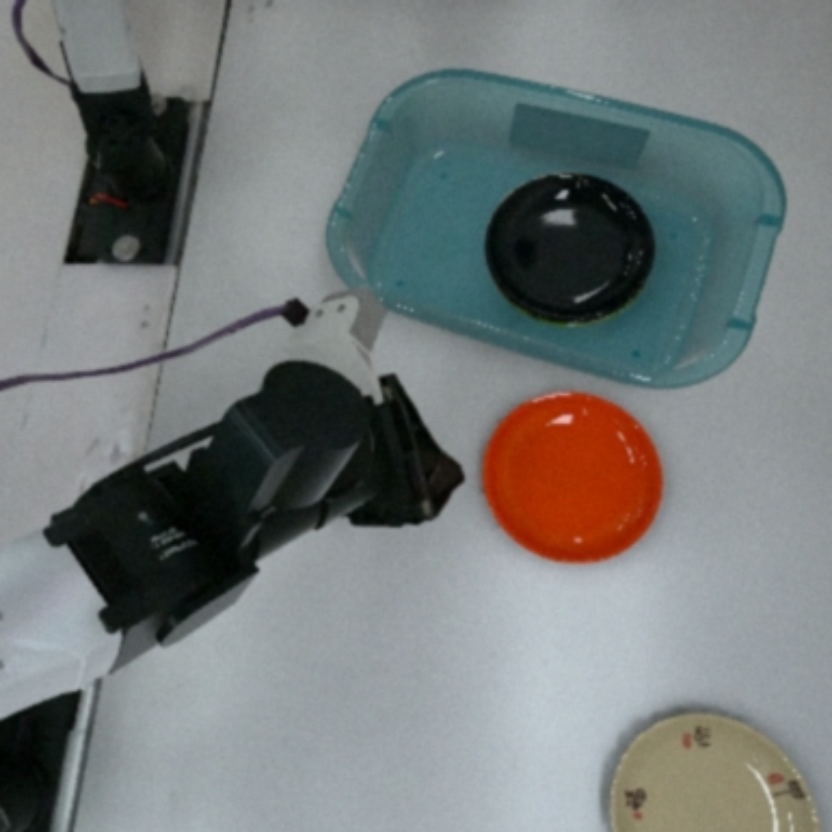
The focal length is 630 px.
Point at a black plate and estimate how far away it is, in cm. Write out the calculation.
Location: (560, 234)
Endpoints: (484, 247), (654, 247)
Span in pixels = 654 - 484 = 170 px
Actual span ~ 15.0 cm
Depth = focal length * actual span / span in pixels = 630 * 15.0 / 170 = 55.6 cm
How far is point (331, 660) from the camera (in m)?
0.55
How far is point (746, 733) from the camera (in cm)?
48.8
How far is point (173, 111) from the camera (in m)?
0.70
